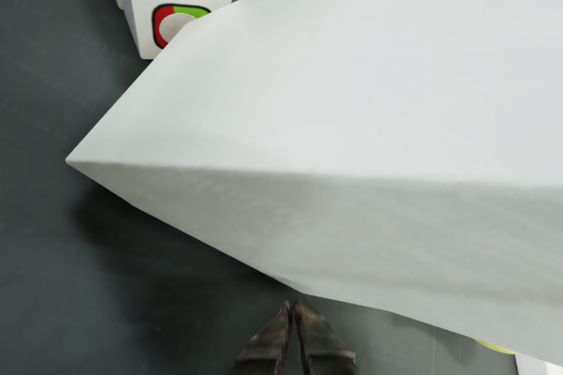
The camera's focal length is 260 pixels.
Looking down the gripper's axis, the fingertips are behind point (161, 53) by 56 millimetres.
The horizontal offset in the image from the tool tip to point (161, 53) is 50 millimetres to the left.
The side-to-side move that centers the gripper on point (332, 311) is 22 millimetres to the right.
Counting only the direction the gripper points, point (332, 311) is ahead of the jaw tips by 28 millimetres.
